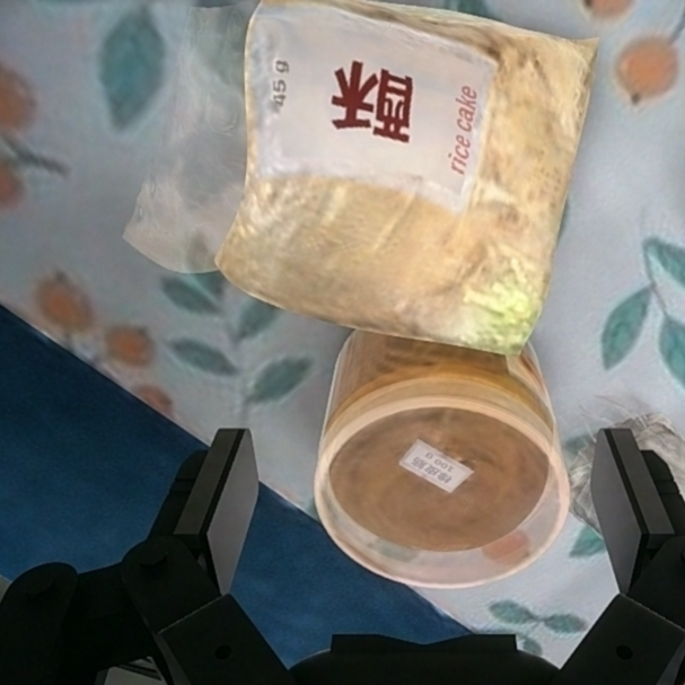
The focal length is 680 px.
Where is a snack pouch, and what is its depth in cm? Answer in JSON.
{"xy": [426, 170], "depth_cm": 16.5}
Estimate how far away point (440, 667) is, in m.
0.109
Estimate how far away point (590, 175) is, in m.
0.231
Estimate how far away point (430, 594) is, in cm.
34.2
